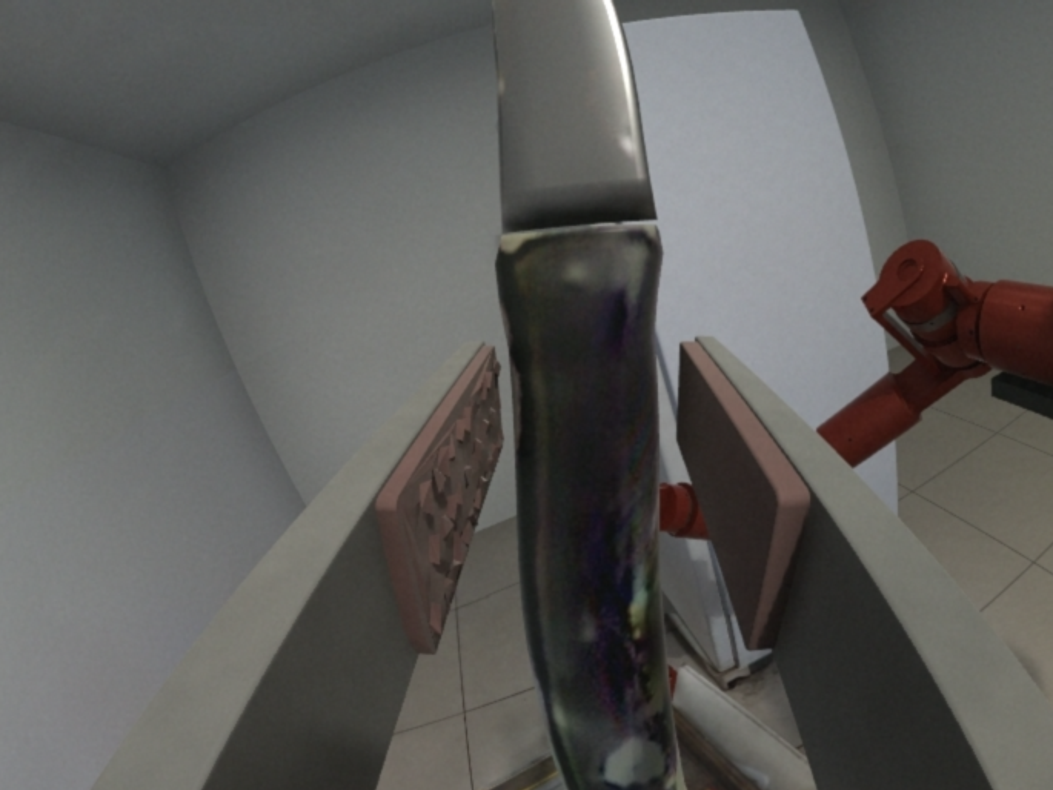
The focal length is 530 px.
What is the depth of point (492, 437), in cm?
8.9
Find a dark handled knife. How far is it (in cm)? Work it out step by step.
Pixel: (591, 675)
Edge pixels: (516, 535), (659, 529)
Span in the image = sqrt((659 - 516)**2 + (535 - 529)**2) = 143 px
True span ~ 2.6 cm
Distance = focal length * true span / span in the image = 530 * 2.6 / 143 = 9.6 cm
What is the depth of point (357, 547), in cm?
4.0
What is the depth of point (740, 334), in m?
1.093
